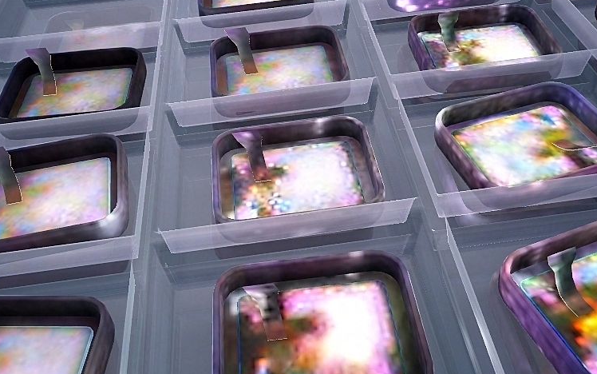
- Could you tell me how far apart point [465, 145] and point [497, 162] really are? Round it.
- I'd say 1 centimetre.
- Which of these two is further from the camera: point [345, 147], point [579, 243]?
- Point [345, 147].
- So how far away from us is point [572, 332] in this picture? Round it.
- The depth is 14 centimetres.
